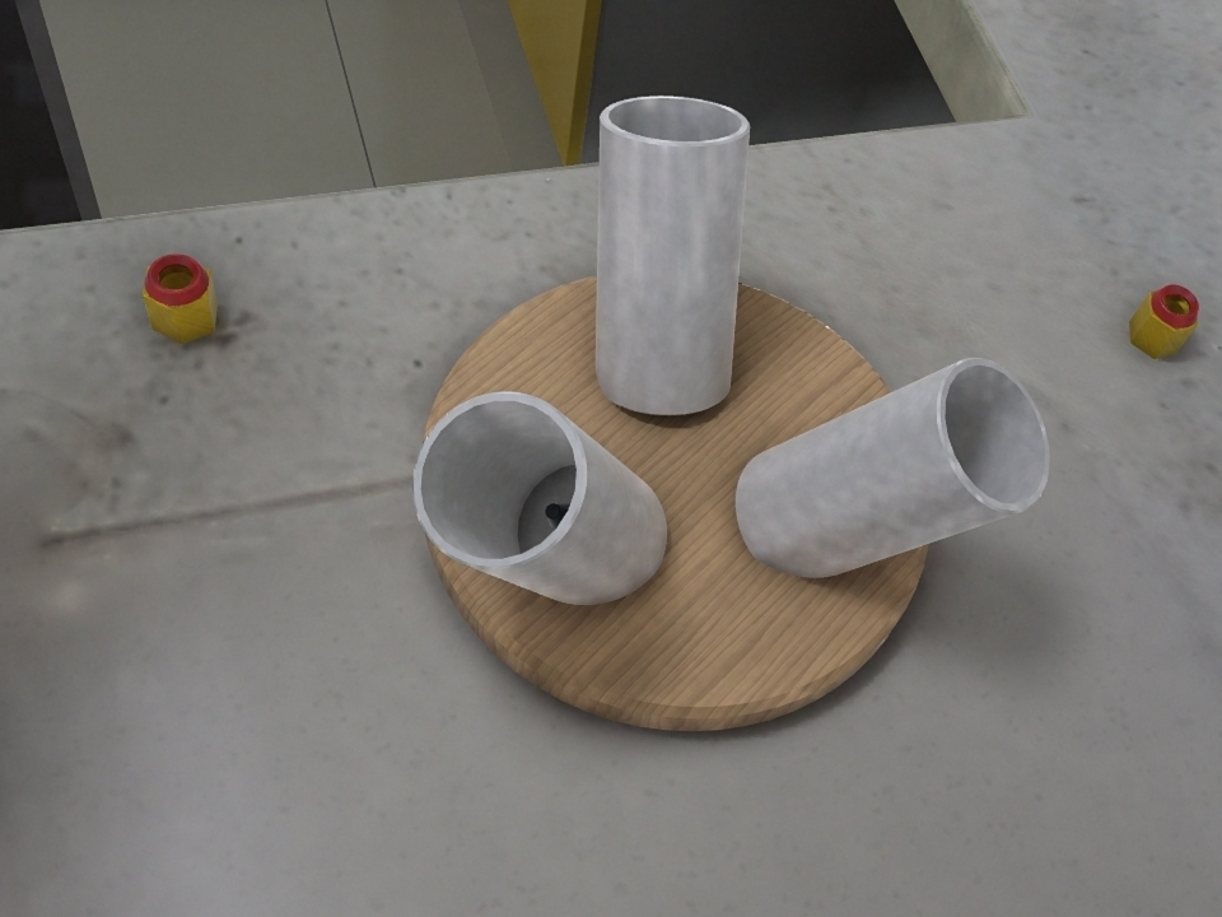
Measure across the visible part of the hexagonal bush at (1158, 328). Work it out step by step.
Real size ≈ 3.2 cm
Edges: (1143, 351), (1187, 289)
Size in the image = √((1187 − 1143)² + (351 − 289)²) = 76 px
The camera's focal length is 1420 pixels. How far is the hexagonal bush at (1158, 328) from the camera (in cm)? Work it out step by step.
Depth = focal length × real size / size in the image = 1420 × 3.2 / 76 = 59.8 cm
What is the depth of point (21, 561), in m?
0.469
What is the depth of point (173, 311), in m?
0.507
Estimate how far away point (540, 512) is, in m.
0.492
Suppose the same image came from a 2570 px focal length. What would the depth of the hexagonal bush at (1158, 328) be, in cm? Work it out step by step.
Depth = focal length × real size / size in the image = 2570 × 3.2 / 76 = 108.2 cm
